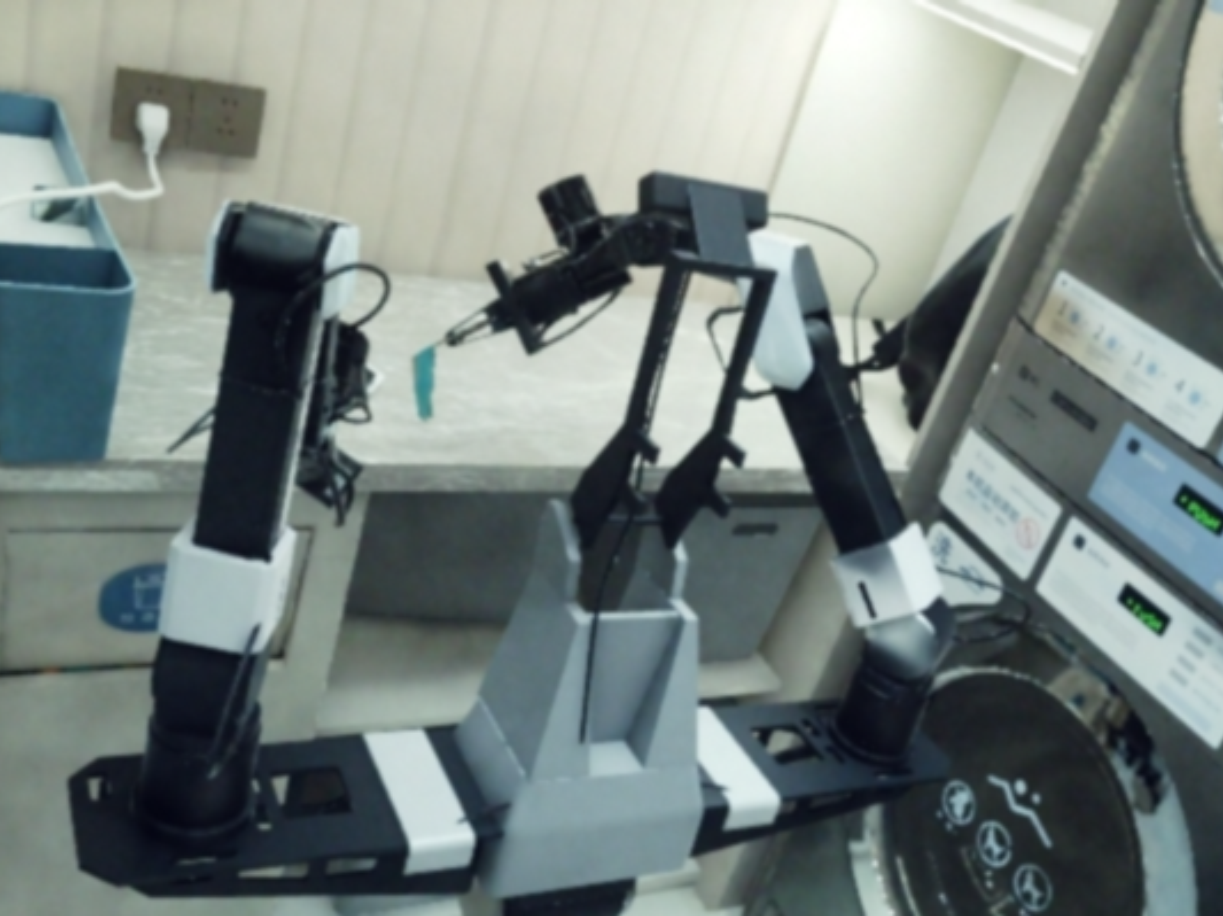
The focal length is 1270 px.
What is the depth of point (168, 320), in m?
1.47
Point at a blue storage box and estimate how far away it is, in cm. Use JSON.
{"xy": [74, 308], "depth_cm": 109.0}
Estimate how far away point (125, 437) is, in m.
1.24
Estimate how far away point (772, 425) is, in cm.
171.8
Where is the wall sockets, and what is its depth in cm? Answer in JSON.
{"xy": [212, 120], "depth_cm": 156.2}
